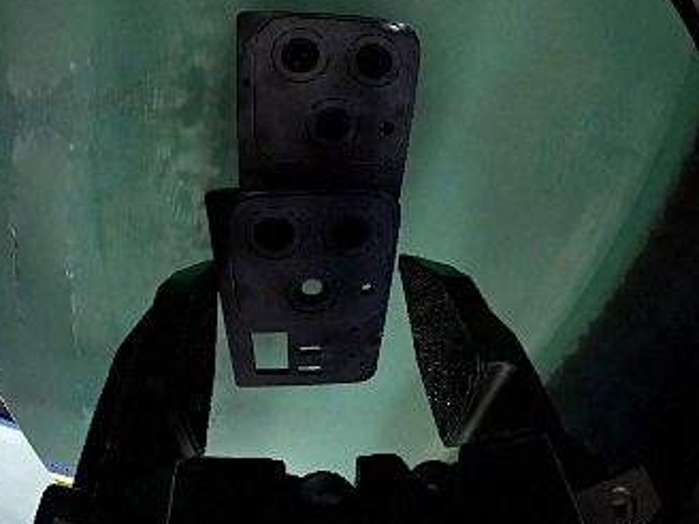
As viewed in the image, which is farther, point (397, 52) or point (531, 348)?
point (531, 348)

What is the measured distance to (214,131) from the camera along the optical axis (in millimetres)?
123

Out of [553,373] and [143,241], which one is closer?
[143,241]

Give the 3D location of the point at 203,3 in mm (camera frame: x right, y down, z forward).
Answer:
(-43, -84, 97)

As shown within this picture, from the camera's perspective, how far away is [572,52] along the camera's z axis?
121mm

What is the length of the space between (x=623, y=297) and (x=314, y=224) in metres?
0.223

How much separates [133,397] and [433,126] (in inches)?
5.02

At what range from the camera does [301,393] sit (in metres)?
0.210

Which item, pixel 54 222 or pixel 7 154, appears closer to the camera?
pixel 7 154

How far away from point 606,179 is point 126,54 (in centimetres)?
20.9

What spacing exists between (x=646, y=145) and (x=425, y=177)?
4.91 inches

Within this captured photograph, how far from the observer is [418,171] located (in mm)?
144

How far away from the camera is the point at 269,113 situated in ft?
0.326

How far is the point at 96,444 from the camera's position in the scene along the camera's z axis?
46mm

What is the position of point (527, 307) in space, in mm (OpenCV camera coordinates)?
(99, 24, 196)

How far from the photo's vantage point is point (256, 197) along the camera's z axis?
0.091 metres

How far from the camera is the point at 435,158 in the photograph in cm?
14.1
